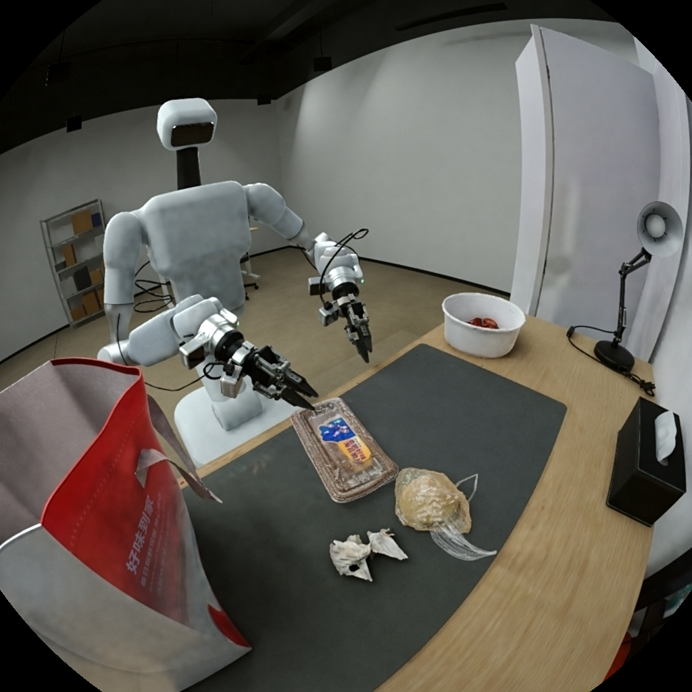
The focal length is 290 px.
Ranking point [363, 634] and the white round bowl at pixel [453, 326] by distance from the camera, which comes out farther? Answer: the white round bowl at pixel [453, 326]
What's the depth of the crumpled white tissue at pixel [342, 556] in this frame? Answer: about 28.3 centimeters
Distance of the clear plastic takeout box at pixel [343, 477] from the lens? Answer: about 38.5 centimeters
I want the one farther from the camera, point [19, 389] or the black tissue box at pixel [650, 437]. Answer: the black tissue box at pixel [650, 437]
